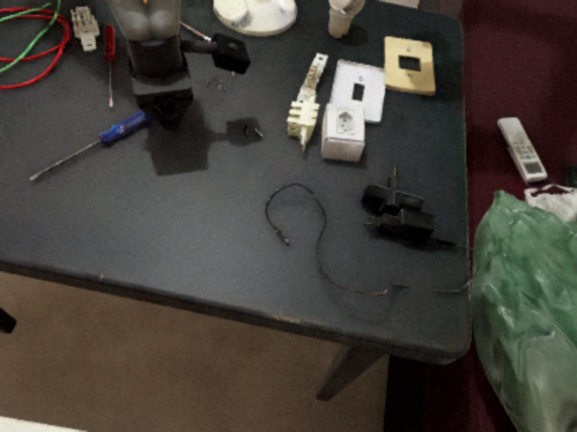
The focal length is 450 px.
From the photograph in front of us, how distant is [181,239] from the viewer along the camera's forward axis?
54.8 centimetres

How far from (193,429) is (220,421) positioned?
6.5 cm

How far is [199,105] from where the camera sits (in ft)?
2.17

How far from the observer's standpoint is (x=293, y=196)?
0.59 metres

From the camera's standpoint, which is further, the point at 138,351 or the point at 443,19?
the point at 138,351

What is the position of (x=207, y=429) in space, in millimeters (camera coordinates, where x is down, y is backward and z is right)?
(515, -1093, -195)

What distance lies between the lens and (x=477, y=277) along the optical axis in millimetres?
640

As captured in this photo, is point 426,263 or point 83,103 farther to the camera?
point 83,103

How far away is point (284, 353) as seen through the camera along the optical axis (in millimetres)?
1200

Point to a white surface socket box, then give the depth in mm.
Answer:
(343,126), 622 mm

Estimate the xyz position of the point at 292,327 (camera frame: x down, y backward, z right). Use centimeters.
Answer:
(12.8, -51.7, 0.5)

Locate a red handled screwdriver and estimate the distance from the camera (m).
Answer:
[108,30], 0.705 m

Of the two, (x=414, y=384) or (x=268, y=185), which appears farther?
(x=414, y=384)

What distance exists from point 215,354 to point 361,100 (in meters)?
0.79

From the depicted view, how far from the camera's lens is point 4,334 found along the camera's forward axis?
3.840 feet

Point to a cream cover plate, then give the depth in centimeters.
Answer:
(404, 78), 71.8 centimeters

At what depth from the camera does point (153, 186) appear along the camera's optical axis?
583 millimetres

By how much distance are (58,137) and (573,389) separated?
0.69 meters

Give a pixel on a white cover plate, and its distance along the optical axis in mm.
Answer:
(366, 80), 714 mm

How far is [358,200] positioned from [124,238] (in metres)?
0.30

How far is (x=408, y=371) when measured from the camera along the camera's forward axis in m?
1.01

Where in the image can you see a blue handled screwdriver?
(130, 124)
